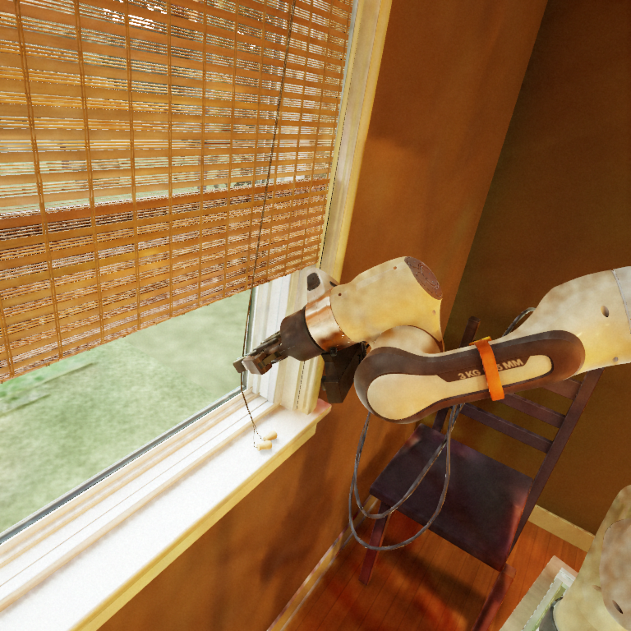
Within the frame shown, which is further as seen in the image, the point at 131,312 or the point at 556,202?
the point at 556,202

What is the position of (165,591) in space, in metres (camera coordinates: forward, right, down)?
(0.862, -0.280, 0.515)

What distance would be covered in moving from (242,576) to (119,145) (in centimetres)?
107.0

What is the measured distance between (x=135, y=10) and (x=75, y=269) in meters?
0.263

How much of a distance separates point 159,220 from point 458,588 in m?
1.896

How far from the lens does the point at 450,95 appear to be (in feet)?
3.778

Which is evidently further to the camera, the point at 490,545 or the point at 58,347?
the point at 490,545

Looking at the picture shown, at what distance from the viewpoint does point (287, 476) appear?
1.165 meters

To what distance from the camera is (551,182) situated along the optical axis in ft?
5.669

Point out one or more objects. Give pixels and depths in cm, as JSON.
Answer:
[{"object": "brown woven blinds", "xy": [122, 290], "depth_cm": 54.7}, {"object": "chair", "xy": [476, 505], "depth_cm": 157.9}]

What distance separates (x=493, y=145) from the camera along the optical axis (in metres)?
1.663

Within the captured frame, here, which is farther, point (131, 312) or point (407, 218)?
point (407, 218)

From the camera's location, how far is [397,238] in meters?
1.202

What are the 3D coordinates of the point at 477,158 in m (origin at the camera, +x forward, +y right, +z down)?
(1.556, 0.547, -0.530)

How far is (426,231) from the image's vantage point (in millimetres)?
1378

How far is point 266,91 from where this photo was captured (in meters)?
0.633

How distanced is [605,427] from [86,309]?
2.036 meters

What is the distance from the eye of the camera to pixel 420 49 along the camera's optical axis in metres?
0.927
